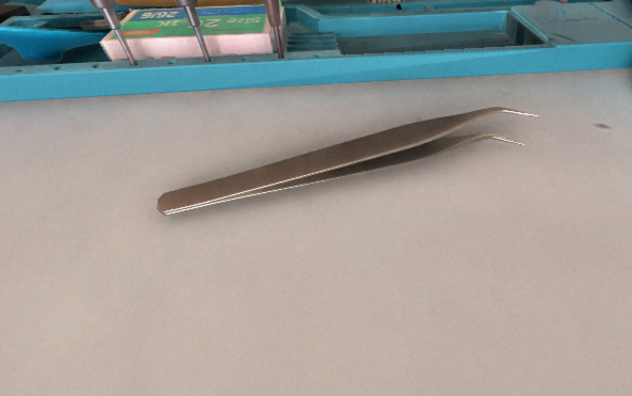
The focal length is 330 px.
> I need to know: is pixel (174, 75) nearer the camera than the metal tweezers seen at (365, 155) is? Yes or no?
No
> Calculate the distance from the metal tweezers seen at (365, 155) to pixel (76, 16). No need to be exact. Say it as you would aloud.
Seven inches
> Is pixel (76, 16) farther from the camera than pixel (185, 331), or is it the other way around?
Pixel (76, 16)
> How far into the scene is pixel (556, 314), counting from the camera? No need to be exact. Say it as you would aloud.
Three inches
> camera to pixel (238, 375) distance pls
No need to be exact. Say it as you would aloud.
Three inches
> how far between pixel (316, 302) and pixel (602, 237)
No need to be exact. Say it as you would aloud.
Three inches
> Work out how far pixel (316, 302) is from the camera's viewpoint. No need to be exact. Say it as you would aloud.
Three inches
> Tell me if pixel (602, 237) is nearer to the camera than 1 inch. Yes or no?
No
